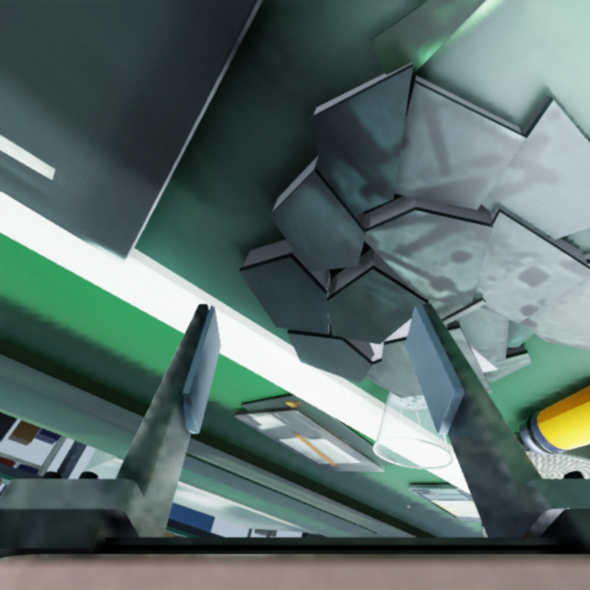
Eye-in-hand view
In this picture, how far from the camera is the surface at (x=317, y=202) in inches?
From where the picture was taken, the surface at (x=317, y=202) is about 6.4 inches away.
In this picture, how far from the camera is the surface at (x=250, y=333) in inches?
From where the picture was taken, the surface at (x=250, y=333) is about 10.9 inches away.
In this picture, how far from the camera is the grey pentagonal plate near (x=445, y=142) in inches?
From where the picture was taken, the grey pentagonal plate near (x=445, y=142) is about 5.5 inches away.
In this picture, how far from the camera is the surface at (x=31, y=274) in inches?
From where the picture was taken, the surface at (x=31, y=274) is about 12.2 inches away.
